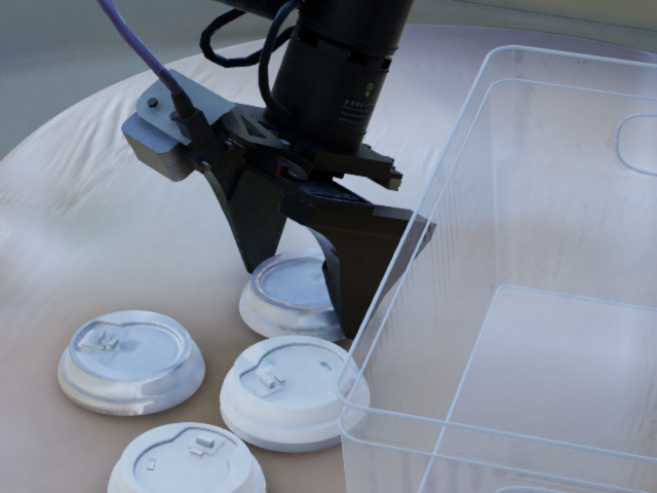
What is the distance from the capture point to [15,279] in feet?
4.451

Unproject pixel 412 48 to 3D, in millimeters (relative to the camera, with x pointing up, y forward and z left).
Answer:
(137, 1601, -58)

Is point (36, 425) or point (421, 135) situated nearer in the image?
point (36, 425)

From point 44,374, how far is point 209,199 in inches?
7.96

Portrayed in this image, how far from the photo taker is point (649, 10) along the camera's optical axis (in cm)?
161.4

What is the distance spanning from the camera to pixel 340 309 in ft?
4.206

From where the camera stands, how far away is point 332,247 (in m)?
1.235

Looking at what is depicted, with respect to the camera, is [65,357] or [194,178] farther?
[194,178]

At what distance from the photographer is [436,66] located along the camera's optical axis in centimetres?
158.0

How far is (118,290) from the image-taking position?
1349mm

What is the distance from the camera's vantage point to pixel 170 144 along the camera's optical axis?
3.944ft

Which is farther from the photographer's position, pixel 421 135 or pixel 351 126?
pixel 421 135

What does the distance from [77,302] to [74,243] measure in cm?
6.2

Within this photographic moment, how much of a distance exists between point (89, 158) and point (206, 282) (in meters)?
0.162

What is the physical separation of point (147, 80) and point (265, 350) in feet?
1.166

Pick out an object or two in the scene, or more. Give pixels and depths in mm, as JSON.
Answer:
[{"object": "cup lid", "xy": [286, 381], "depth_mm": 1240}]

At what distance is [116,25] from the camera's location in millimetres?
1187

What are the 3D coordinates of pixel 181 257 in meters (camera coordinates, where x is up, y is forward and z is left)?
(-0.006, 1.379, 0.088)
